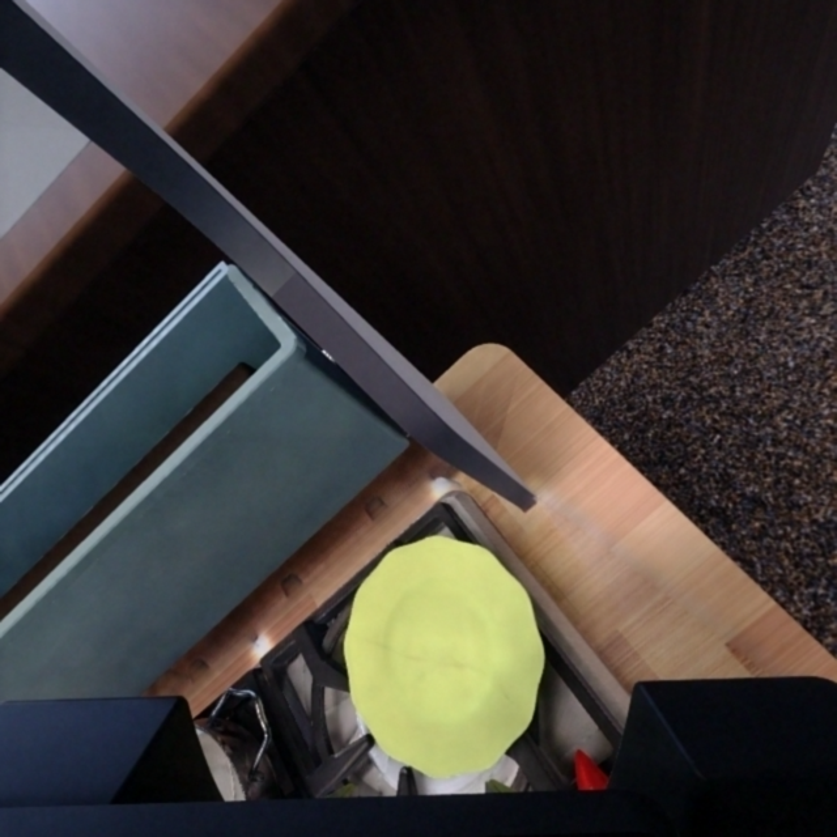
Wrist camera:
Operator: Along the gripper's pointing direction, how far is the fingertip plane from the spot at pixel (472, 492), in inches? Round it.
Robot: 6 in
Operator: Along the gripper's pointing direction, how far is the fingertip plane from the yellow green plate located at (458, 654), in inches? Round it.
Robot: 4 in
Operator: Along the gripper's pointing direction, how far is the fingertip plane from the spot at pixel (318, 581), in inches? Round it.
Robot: 7 in
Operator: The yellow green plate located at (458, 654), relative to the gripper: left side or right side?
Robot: right
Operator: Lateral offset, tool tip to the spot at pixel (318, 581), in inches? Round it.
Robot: 2 in left
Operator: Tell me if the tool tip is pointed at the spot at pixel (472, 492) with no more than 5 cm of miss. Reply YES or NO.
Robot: YES
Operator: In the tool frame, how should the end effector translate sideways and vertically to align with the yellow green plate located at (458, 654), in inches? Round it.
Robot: 1 in right, 1 in down
